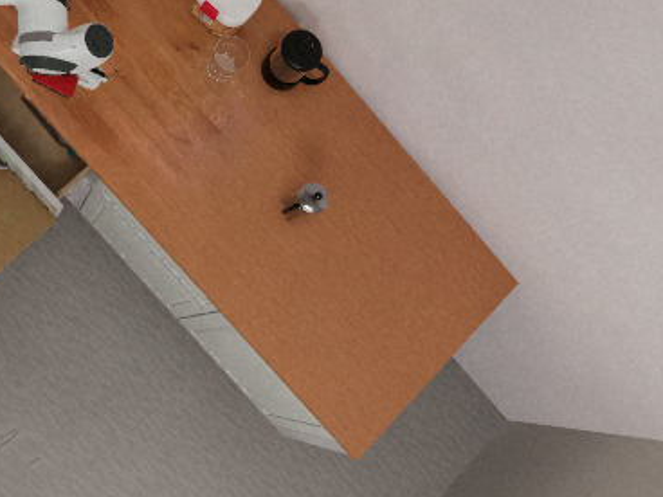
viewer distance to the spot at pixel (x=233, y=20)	2.26 metres
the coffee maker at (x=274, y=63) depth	2.34 metres
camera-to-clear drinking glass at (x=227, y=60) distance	2.38 metres
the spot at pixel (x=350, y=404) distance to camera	2.41 metres
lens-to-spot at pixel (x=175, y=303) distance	2.79 metres
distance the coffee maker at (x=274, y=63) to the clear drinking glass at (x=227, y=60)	0.13 metres
